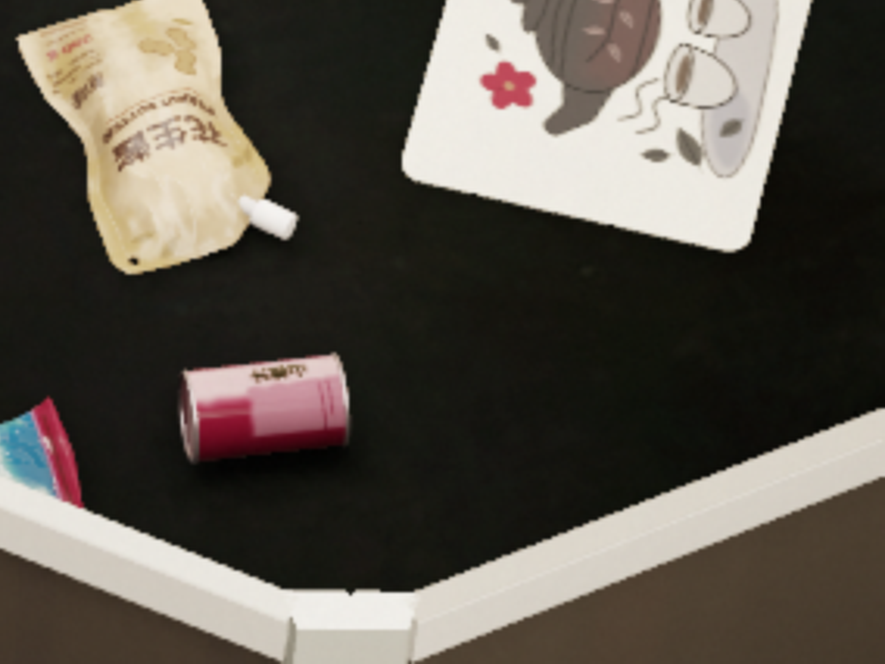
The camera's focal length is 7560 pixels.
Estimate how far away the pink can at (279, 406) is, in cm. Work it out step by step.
Physical size ≈ 9.7 cm
Edge pixels: (181, 418), (348, 398)
Size in the image = √((348 - 181)² + (418 - 398)²) = 168 px
Depth = focal length · physical size / size in the image = 7560 · 9.7 / 168 = 436.5 cm
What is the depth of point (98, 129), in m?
4.424
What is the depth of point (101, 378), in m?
4.320
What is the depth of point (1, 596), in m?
3.085
